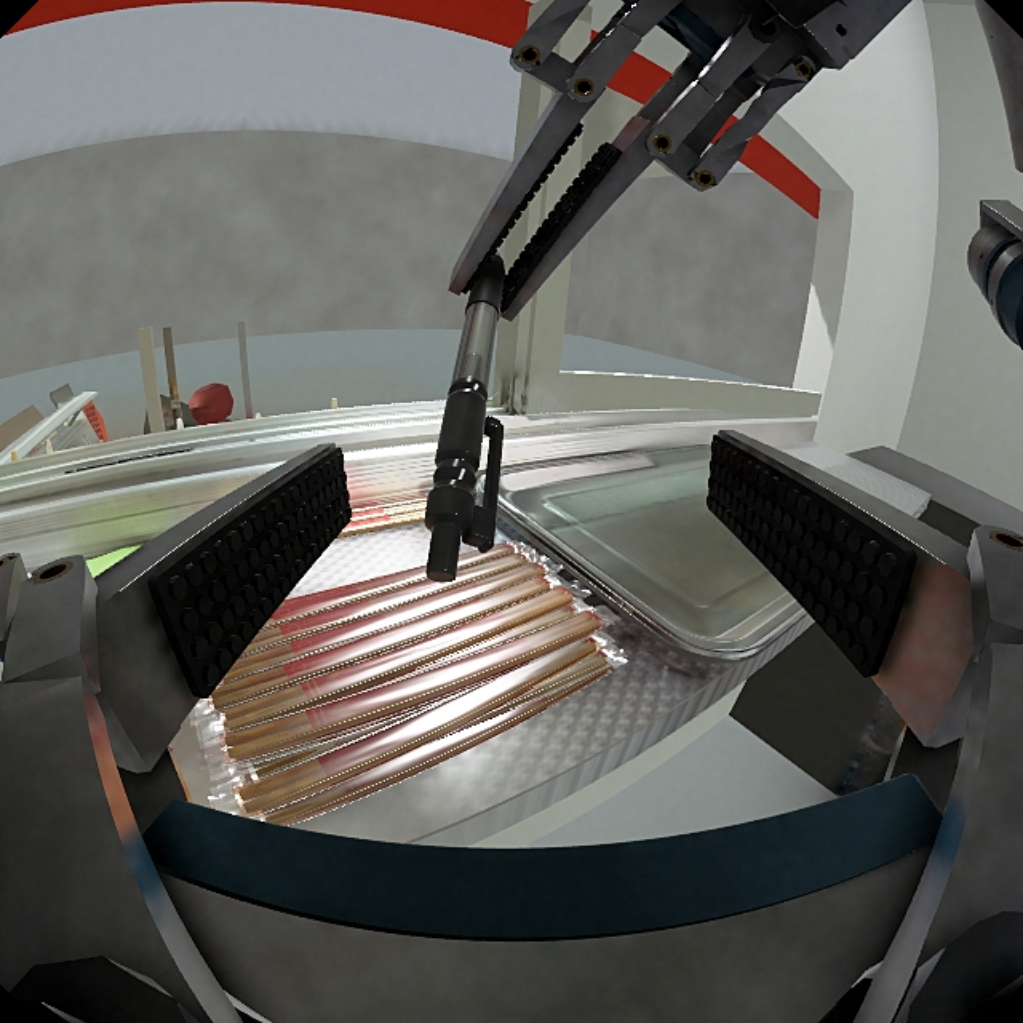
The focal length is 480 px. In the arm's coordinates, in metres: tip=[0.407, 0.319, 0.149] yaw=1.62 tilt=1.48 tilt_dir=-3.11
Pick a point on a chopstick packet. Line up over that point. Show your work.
Chopstick packet: pixel (421, 608)
Going straight down, the gripper lands at: (493, 762)
Error right in the picture ≈ -0.043 m
Error up in the picture ≈ 0.067 m
Picture right, in the arm's axes = (cos(yaw), sin(yaw)) = (cos(1.62), sin(1.62)) = (-0.049, 0.999)
Picture up, in the arm's axes = (-sin(yaw), cos(yaw)) = (-0.999, -0.049)
Move = error right × picture right + error up × picture up = -0.043 × (-0.049, 0.999) + 0.067 × (-0.999, -0.049) = (-0.065, -0.046) m
New position = tip + move = (0.407, 0.319) + (-0.065, -0.046) = (0.342, 0.273) m
Distance to move = √((-0.065)² + (-0.046)²) = 0.080 m
Lined up before moving (within 0.02 m)? 0.080 ≥ 0.02, so no
